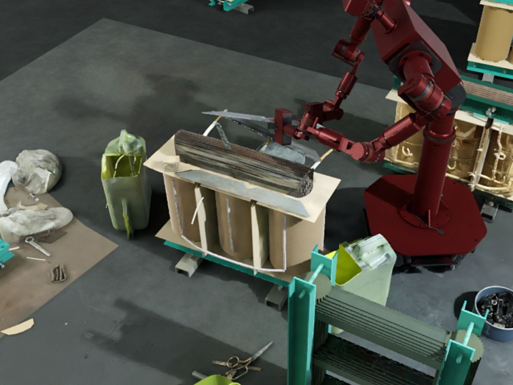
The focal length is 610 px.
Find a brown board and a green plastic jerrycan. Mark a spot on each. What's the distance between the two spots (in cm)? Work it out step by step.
Brown board: pixel (20, 290), depth ≈ 276.1 cm
Green plastic jerrycan: pixel (118, 184), depth ≈ 287.4 cm
Offset in the image plane ≈ 62.2 cm
Depth offset = 287.4 - 276.1 = 11.3 cm
Straight-line distance = √(offset in the image plane² + depth offset²) = √(62.2² + 11.3²) = 63.2 cm
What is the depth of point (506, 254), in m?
3.142
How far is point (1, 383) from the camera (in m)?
2.417
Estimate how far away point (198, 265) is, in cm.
293.7
